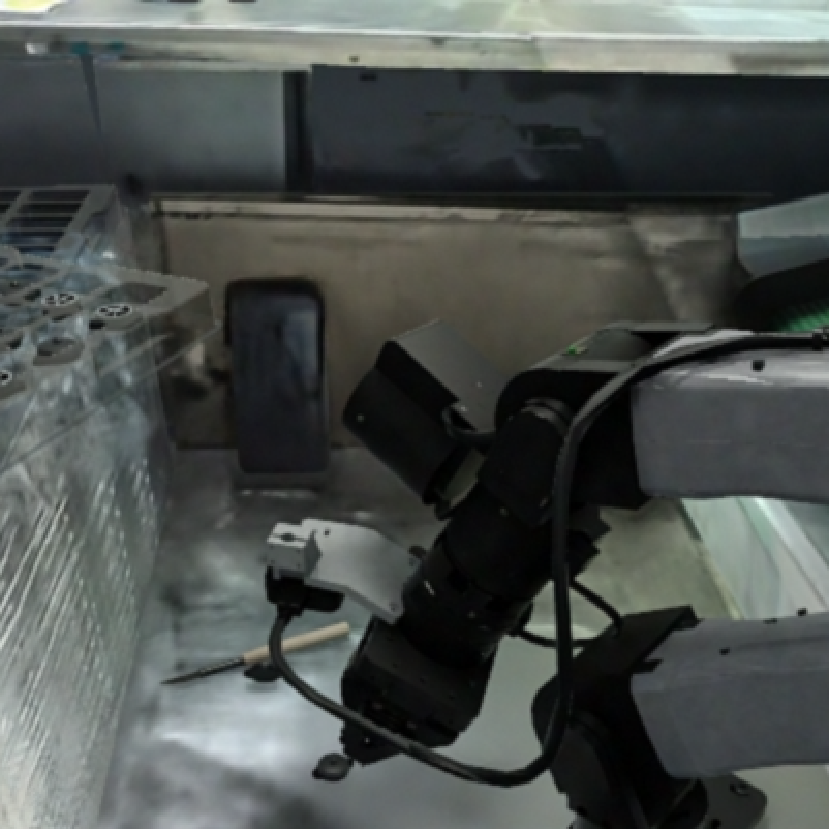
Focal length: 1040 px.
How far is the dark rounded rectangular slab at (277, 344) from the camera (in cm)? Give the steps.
Physical span ≈ 17.0 cm
Opposite edges: (275, 274), (283, 473)
Span in the image = √((283 − 275)² + (473 − 274)²) = 199 px
Distance = focal length × physical span ÷ span in the image = 1040 × 17.0 ÷ 199 = 88.8 cm
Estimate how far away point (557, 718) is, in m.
0.382
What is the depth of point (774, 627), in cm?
43.4
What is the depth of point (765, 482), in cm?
38.0
